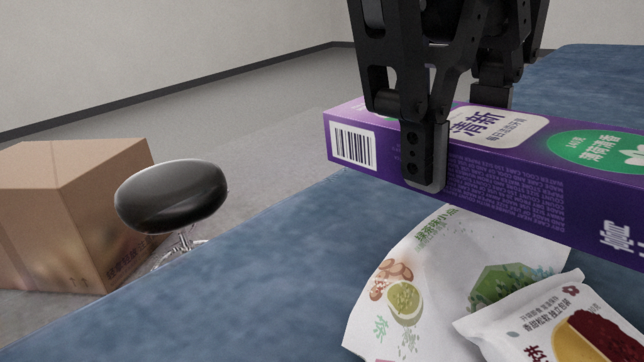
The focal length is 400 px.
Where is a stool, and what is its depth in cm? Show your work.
Pixel: (172, 190)
Edges: (131, 228), (225, 178)
Size in pixels = sqrt((225 - 131)^2 + (228 - 178)^2) = 106 px
True size ≈ 28.8 cm
Depth = focal length * true size / size in pixels = 400 * 28.8 / 106 = 108.7 cm
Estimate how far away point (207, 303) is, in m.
0.281
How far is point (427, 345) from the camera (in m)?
0.205
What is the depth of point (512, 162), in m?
0.168
